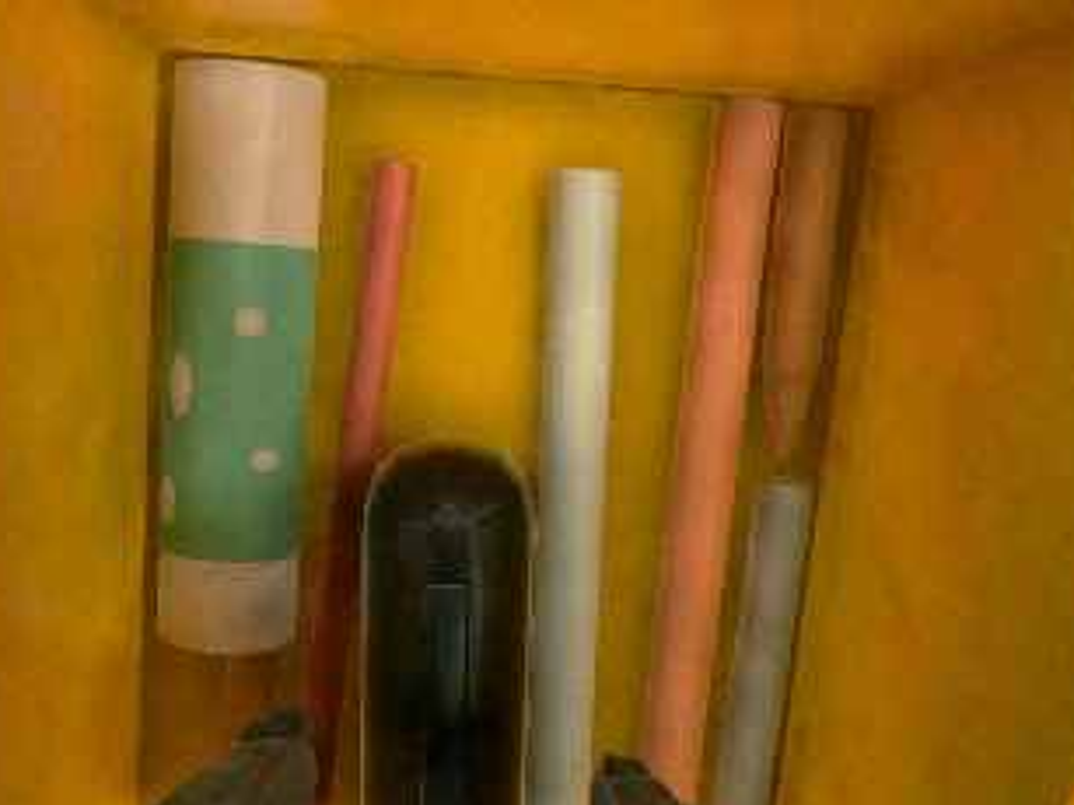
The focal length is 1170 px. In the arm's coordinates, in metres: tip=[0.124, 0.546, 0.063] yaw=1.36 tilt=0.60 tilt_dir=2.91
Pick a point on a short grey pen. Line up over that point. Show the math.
Short grey pen: at (767, 638)
Where the gripper would land: (452, 694)
Gap right in the picture: about 0.046 m
Gap up in the picture: about 0.002 m
Picture right, in the arm's axes = (cos(yaw), sin(yaw)) = (cos(1.36), sin(1.36)) = (0.209, 0.978)
Picture up, in the arm's axes = (-sin(yaw), cos(yaw)) = (-0.978, 0.209)
Move = gap right * picture right + gap up * picture up = 0.046 * (0.209, 0.978) + 0.002 * (-0.978, 0.209) = (0.008, 0.045) m
New position = tip + move = (0.124, 0.546) + (0.008, 0.045) = (0.132, 0.591) m
Distance to move = sqrt(0.008^2 + 0.045^2) = 0.046 m
Lined up to begin with (within 0.02 m)? 0.046 >= 0.02, so no
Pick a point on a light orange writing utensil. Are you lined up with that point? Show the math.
Light orange writing utensil: at (683, 642)
Where the gripper would land: (452, 694)
Gap right in the picture: about 0.033 m
Gap up in the picture: about 0.002 m
Picture right, in the arm's axes = (cos(yaw), sin(yaw)) = (cos(1.36), sin(1.36)) = (0.209, 0.978)
Picture up, in the arm's axes = (-sin(yaw), cos(yaw)) = (-0.978, 0.209)
Move = gap right * picture right + gap up * picture up = 0.033 * (0.209, 0.978) + 0.002 * (-0.978, 0.209) = (0.005, 0.033) m
New position = tip + move = (0.124, 0.546) + (0.005, 0.033) = (0.129, 0.579) m
Distance to move = sqrt(0.005^2 + 0.033^2) = 0.033 m
Lined up (within 0.02 m)? 0.033 >= 0.02, so no
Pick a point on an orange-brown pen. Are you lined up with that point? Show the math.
Orange-brown pen: at (788, 386)
Where the gripper would land: (452, 694)
Gap right in the picture: about 0.046 m
Gap up in the picture: about 0.038 m
Picture right, in the arm's axes = (cos(yaw), sin(yaw)) = (cos(1.36), sin(1.36)) = (0.209, 0.978)
Picture up, in the arm's axes = (-sin(yaw), cos(yaw)) = (-0.978, 0.209)
Move = gap right * picture right + gap up * picture up = 0.046 * (0.209, 0.978) + 0.038 * (-0.978, 0.209) = (-0.028, 0.053) m
New position = tip + move = (0.124, 0.546) + (-0.028, 0.053) = (0.096, 0.599) m
Distance to move = sqrt((-0.028)^2 + 0.053^2) = 0.060 m
Lined up (within 0.02 m)? 0.060 >= 0.02, so no
